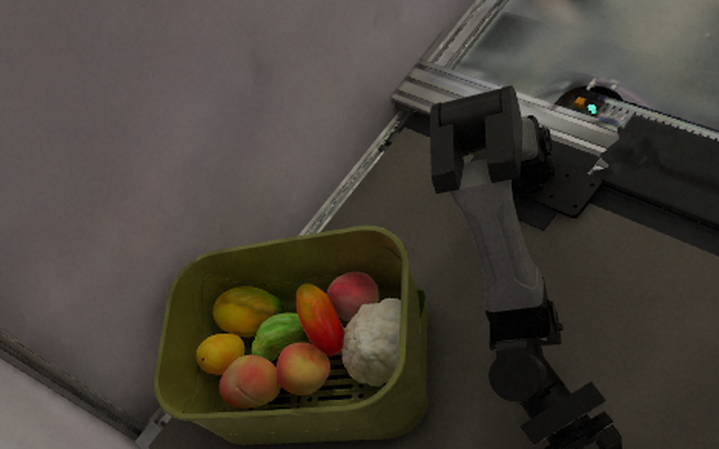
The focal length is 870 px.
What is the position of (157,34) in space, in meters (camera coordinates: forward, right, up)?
(1.182, -0.276, 0.260)

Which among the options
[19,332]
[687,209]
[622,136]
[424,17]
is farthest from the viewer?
[424,17]

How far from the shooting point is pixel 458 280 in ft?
4.44

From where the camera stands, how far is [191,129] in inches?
50.82

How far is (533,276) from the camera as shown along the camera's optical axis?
1085mm

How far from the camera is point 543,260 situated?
1322mm

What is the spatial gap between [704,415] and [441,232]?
0.46m

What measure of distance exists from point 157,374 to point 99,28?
1.624ft

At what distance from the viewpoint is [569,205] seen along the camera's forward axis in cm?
134.5

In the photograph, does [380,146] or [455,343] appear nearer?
[455,343]

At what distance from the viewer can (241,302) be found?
1353 millimetres

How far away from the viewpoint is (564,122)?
1.44m

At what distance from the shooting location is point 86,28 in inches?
43.17

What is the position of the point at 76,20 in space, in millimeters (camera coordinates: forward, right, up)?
(1081, -358, 259)

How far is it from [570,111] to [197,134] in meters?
0.58

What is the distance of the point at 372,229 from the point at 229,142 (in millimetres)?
282

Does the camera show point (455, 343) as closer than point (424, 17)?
Yes
